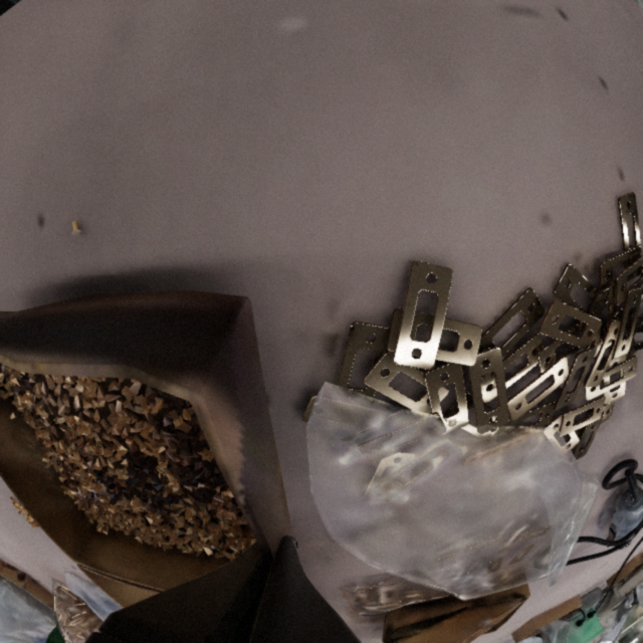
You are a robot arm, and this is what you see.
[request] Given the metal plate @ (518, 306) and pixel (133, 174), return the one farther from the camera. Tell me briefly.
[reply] the metal plate @ (518, 306)
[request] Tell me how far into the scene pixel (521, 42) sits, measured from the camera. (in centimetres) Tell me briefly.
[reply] Maybe 7.7 cm.
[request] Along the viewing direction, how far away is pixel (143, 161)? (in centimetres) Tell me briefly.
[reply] Somewhere near 9.3 cm.
